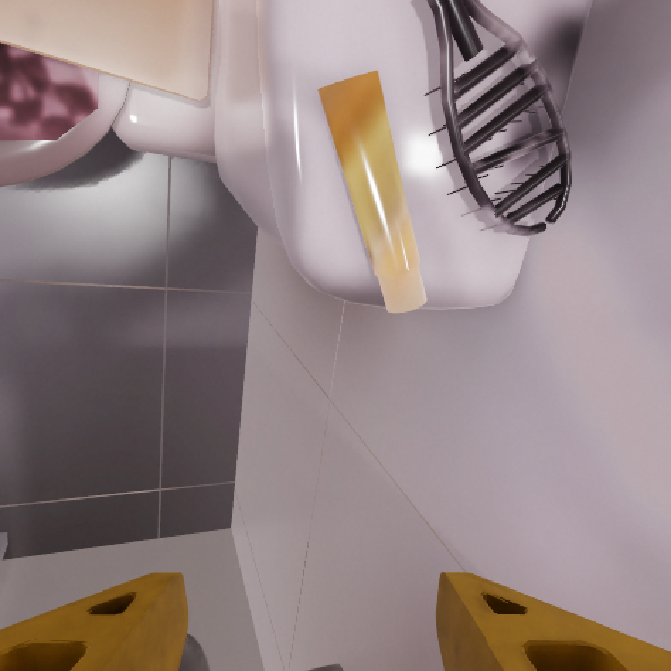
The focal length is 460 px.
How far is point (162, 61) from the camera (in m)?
0.441
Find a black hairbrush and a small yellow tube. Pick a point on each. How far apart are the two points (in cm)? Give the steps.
Black hairbrush: pixel (445, 20), depth ~ 18.9 cm
Small yellow tube: pixel (348, 105), depth ~ 19.5 cm
Gap in the image plane ~ 5.1 cm
Depth gap = 19.5 - 18.9 = 0.6 cm
Total distance = sqrt(gap in the image plane**2 + depth gap**2) = sqrt(5.1**2 + 0.6**2) = 5.1 cm
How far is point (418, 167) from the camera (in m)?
0.226
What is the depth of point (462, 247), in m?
0.250
